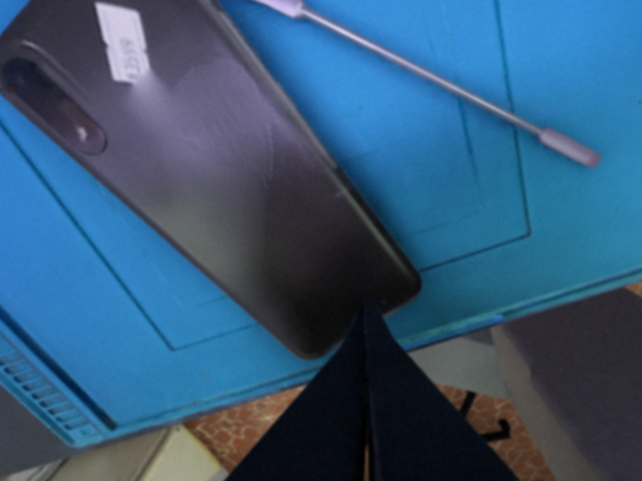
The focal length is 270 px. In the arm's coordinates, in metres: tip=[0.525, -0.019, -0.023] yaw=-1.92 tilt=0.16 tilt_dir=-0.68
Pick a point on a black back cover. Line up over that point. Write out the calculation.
Black back cover: at (117, 103)
Going straight down, the gripper lands at: (365, 293)
Offset right in the picture ≈ -0.084 m
Offset up in the picture ≈ 0.078 m
Picture right, in the arm's axes = (cos(yaw), sin(yaw)) = (cos(-1.92), sin(-1.92)) = (-0.342, -0.940)
Picture up, in the arm's axes = (-sin(yaw), cos(yaw)) = (0.940, -0.342)
Move = offset right · picture right + offset up · picture up = -0.084 · (-0.342, -0.940) + 0.078 · (0.940, -0.342) = (0.102, 0.052) m
New position = tip + move = (0.525, -0.019) + (0.102, 0.052) = (0.627, 0.033) m
Length of the move = √(0.102² + 0.052²) = 0.114 m
Already lined up (within 0.02 m)? 0.114 ≥ 0.02, so no
